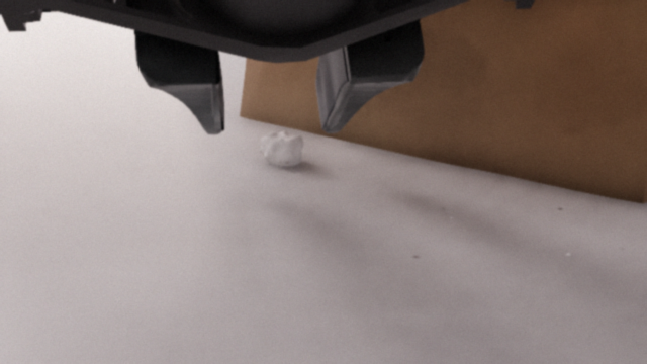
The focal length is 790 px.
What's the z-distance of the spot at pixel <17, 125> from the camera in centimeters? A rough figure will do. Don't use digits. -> Forty centimetres.
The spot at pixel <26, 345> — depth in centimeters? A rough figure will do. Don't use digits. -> Nineteen centimetres.
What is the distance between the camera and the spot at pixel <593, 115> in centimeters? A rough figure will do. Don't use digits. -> Twenty-eight centimetres.
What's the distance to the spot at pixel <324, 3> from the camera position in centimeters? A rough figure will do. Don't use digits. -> Twenty-one centimetres.
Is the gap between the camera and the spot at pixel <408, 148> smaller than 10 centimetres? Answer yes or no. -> No.
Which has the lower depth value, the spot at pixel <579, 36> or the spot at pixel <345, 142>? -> The spot at pixel <579, 36>.
